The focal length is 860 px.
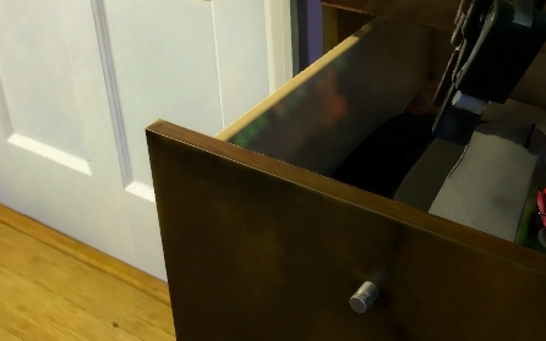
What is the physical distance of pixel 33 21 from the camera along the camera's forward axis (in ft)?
5.612

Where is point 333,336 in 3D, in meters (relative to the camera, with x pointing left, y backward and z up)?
(-0.039, -0.565, -0.109)

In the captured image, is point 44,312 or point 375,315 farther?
point 44,312

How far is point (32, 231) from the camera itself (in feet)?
6.731

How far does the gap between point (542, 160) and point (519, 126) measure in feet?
0.133

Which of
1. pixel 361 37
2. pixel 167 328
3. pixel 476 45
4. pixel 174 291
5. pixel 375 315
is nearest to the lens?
pixel 476 45

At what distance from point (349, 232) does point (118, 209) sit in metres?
1.384

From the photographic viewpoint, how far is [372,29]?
733mm

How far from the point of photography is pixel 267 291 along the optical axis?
1.913 feet

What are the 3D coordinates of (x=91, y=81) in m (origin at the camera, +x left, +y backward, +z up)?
(0.358, -1.664, 0.176)

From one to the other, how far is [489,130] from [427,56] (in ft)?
0.475

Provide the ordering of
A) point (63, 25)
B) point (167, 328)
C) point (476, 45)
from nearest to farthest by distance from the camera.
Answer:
1. point (476, 45)
2. point (63, 25)
3. point (167, 328)

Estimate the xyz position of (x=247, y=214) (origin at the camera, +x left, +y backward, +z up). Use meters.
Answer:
(0.016, -0.554, -0.028)

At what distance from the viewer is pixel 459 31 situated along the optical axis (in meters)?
0.509

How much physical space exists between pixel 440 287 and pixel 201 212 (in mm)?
175

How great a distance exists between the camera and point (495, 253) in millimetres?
453

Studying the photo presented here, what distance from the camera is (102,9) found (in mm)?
1558

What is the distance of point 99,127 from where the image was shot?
67.93 inches

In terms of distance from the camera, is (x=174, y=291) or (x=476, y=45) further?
(x=174, y=291)

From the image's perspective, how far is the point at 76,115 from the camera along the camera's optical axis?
178.8 centimetres

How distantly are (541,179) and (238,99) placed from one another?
0.784 meters

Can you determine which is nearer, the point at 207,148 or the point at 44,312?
the point at 207,148

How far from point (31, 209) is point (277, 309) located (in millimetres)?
1594
